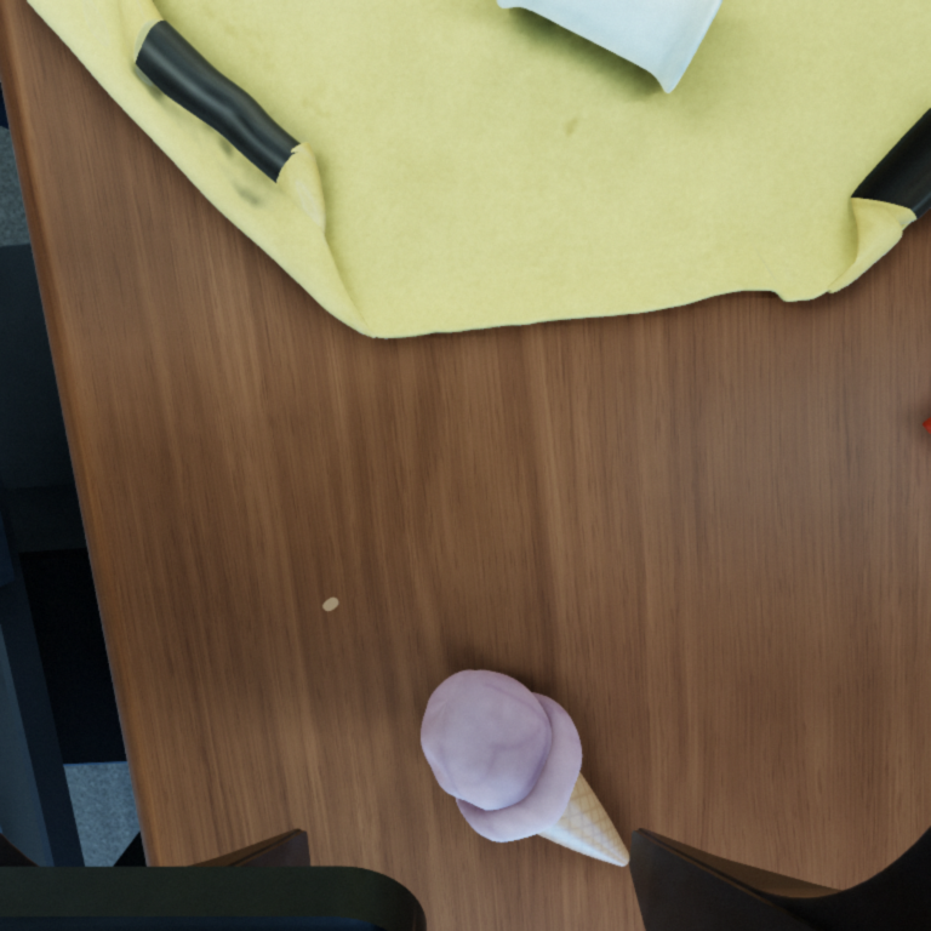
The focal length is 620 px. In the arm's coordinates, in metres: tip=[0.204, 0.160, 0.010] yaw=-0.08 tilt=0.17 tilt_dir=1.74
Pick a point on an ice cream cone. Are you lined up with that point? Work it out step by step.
Ice cream cone: pixel (514, 736)
Spot straight below the gripper: (472, 785)
Offset right in the image ≈ 0.011 m
Offset up in the image ≈ 0.012 m
Image right, in the arm's axes = (cos(yaw), sin(yaw)) = (cos(-0.08), sin(-0.08)) = (0.997, -0.080)
Image up, in the arm's axes = (-sin(yaw), cos(yaw)) = (0.080, 0.997)
Move = offset right · image right + offset up · image up = 0.011 · (0.997, -0.080) + 0.012 · (0.080, 0.997) = (0.012, 0.011) m
New position = tip + move = (0.204, 0.160) + (0.012, 0.011) = (0.216, 0.171) m
Distance to move = √(0.012² + 0.011²) = 0.016 m
Lined up (within 0.02 m)? 0.016 < 0.02, so yes
